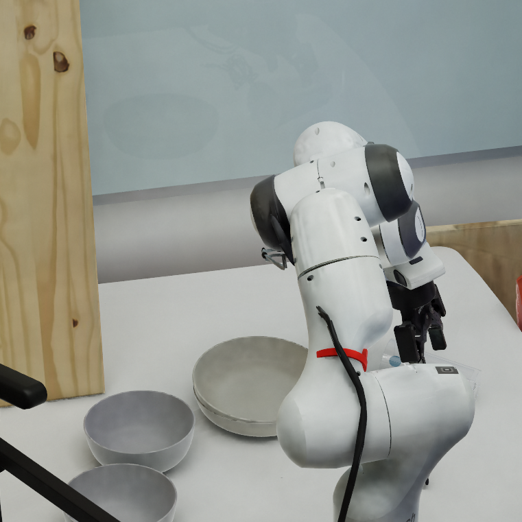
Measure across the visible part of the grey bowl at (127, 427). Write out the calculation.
Real size ≈ 17.3 cm
Edges: (83, 422), (192, 436)
Size in the image = √((192 − 83)² + (436 − 422)²) = 110 px
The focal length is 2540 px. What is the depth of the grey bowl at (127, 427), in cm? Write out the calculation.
Distance from the camera = focal length × real size / size in the image = 2540 × 17.3 / 110 = 399.5 cm
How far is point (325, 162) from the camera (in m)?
3.340
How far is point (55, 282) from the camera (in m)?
3.903
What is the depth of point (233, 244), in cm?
438.8
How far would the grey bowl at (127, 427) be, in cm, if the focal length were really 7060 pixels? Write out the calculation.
Distance from the camera = focal length × real size / size in the image = 7060 × 17.3 / 110 = 1110.3 cm
